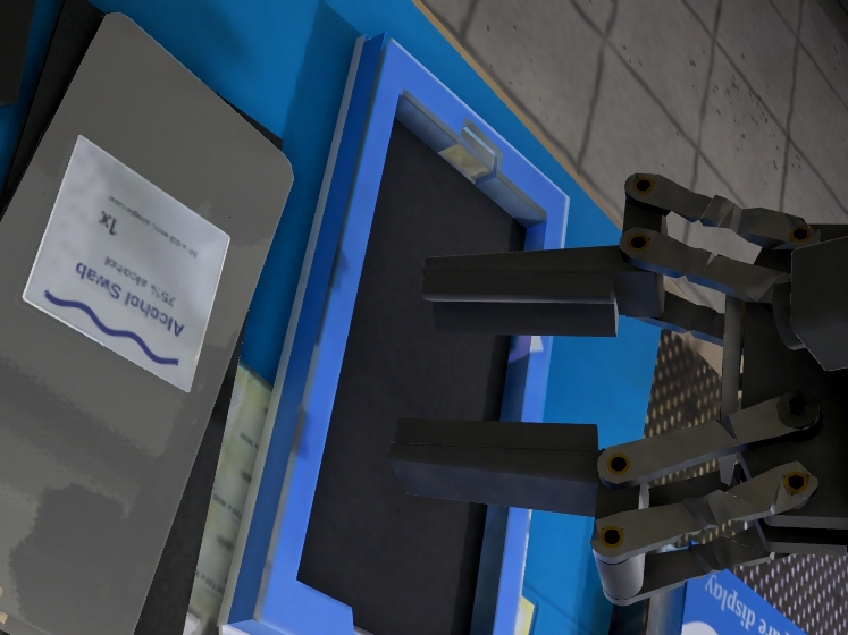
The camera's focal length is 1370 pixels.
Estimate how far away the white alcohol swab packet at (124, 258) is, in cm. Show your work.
Physical size ≈ 5.1 cm
Edges: (49, 216), (211, 308)
Size in pixels = √((211 - 49)² + (308 - 216)²) = 186 px
Depth = focal length · physical size / size in pixels = 1370 · 5.1 / 186 = 37.6 cm
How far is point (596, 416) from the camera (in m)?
0.528
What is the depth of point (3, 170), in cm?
34.4
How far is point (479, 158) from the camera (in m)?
0.481
